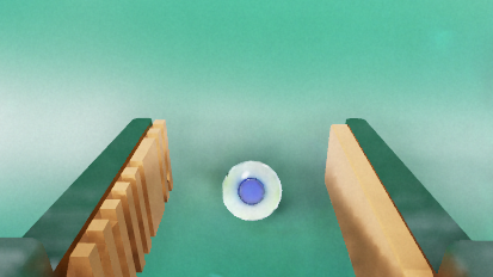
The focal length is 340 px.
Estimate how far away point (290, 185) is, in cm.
8.6
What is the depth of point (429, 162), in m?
0.084
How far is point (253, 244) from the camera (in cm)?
8.6
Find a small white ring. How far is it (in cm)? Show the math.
Pixel: (251, 201)
Edges: (222, 191), (281, 191)
Size in pixels = 281 - 222 = 59 px
Physical size: about 1.4 cm
Distance from the camera = focal length * physical size / size in pixels = 340 * 1.4 / 59 = 8.1 cm
